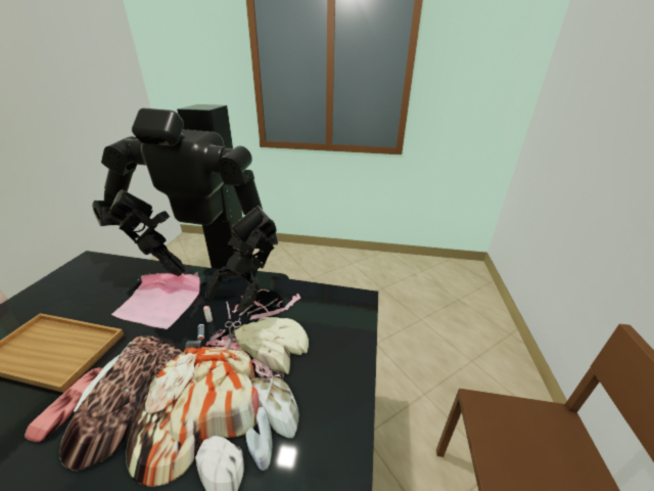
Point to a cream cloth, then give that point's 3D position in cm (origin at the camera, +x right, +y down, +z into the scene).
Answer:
(277, 343), at (-16.0, 31.6, 99.4)

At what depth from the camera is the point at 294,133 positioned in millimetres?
2458

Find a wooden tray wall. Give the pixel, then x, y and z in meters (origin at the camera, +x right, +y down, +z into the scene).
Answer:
[73,321], at (-0.878, 0.263, 1.063)

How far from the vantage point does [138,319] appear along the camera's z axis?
3.636 ft

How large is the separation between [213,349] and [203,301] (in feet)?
0.881

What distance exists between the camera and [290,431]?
77.0 cm

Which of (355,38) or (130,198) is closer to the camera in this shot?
(130,198)

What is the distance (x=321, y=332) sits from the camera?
106.7 cm

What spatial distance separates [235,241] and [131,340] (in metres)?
0.531

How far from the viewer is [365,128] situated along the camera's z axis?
2.352 meters

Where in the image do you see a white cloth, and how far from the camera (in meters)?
[212,466], 0.692 meters

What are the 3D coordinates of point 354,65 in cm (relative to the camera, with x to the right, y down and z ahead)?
(19.0, -125.8, 215.7)

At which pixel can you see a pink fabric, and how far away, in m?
(164, 294), 1.209 m

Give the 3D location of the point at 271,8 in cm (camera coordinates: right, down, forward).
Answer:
(-37.5, -159.2, 206.9)

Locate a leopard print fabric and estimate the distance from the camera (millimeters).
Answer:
(111, 393), 818 millimeters

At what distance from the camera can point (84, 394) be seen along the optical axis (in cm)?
82.6

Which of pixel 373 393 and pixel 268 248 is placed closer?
pixel 373 393

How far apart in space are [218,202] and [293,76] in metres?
1.393

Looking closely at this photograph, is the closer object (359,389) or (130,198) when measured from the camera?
(359,389)

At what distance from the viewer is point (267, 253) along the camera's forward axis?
103.4cm

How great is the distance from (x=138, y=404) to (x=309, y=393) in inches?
17.61

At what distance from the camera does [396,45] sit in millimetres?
2057
